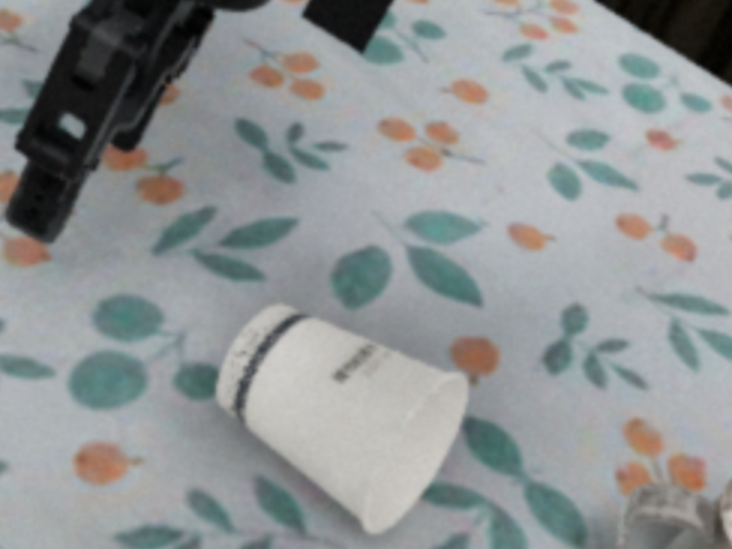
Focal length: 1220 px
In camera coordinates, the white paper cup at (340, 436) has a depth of 480 millimetres.
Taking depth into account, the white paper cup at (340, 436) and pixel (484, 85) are 365 millimetres apart.
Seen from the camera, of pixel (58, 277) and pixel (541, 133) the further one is pixel (541, 133).
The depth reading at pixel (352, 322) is 601 millimetres.
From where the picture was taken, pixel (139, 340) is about 561 millimetres away.
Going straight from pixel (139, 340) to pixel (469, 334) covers 165 millimetres.
